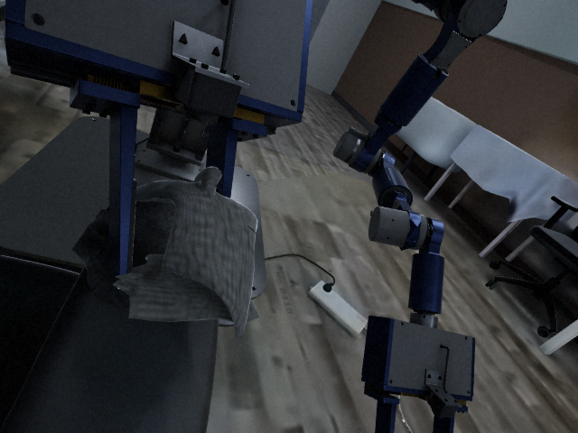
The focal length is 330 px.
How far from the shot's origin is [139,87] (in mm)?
165

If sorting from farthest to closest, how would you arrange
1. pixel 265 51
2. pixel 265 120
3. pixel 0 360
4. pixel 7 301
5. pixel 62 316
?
pixel 7 301
pixel 0 360
pixel 265 120
pixel 265 51
pixel 62 316

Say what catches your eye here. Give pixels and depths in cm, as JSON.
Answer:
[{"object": "cloth", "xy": [201, 248], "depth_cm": 16.4}, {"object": "white power strip", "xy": [333, 307], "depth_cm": 126.0}]

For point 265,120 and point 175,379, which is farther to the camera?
point 265,120

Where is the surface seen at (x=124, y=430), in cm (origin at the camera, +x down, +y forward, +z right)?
(9.8, 15.2, -7.6)

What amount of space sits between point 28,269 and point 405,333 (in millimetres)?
461

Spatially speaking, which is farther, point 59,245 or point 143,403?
point 59,245

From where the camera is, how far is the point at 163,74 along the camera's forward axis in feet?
0.544

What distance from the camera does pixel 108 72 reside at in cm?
15.9

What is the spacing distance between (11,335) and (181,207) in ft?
0.903

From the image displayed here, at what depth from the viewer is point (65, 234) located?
0.575 m

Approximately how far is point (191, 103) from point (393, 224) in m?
0.378

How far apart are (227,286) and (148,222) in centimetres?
11.4

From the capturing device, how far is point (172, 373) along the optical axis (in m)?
0.182

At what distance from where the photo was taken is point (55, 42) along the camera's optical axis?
13.8 cm

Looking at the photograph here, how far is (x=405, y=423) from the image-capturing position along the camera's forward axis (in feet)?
3.352

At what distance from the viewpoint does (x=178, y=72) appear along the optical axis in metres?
0.170

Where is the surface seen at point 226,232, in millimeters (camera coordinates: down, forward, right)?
(8, 177, -33)
